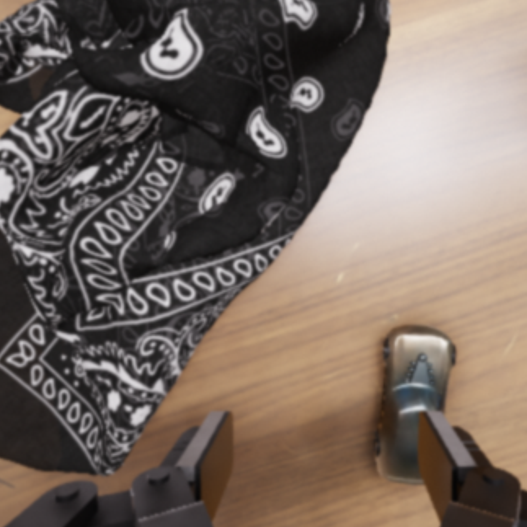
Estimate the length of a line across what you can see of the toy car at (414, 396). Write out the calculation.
Real span ≈ 8.0 cm
Edge pixels: (406, 484), (422, 324)
Apparent span = √((422 - 406)² + (484 - 324)²) = 161 px
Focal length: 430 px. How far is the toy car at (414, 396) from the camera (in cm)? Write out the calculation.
Depth = focal length · real span / apparent span = 430 · 8.0 / 161 = 21.4 cm
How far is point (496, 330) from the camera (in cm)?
22.8
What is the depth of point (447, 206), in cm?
22.5
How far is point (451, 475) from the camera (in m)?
0.111
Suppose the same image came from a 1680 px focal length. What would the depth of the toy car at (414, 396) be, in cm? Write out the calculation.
Depth = focal length · real span / apparent span = 1680 · 8.0 / 161 = 83.5 cm
